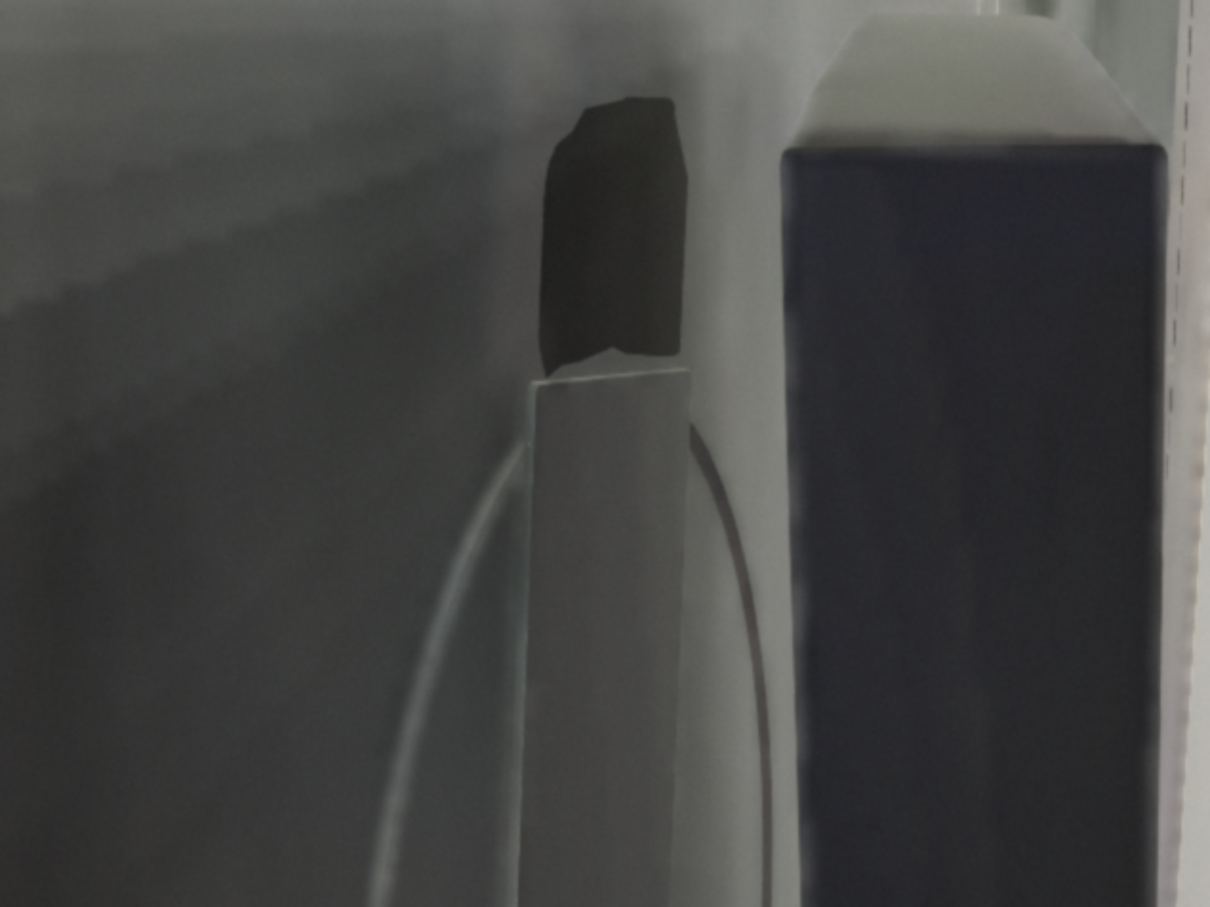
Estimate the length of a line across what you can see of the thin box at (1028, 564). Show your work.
Actual span ≈ 2.0 cm
Endpoints: (788, 564), (1161, 564)
Span in pixels = 1161 - 788 = 373 px
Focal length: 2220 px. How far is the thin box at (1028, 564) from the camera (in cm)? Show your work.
Depth = focal length · actual span / span in pixels = 2220 · 2.0 / 373 = 11.9 cm
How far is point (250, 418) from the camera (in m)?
0.16
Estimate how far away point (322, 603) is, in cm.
17.0
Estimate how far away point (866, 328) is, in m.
0.12
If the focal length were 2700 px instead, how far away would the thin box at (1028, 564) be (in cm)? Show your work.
Depth = focal length · actual span / span in pixels = 2700 · 2.0 / 373 = 14.5 cm
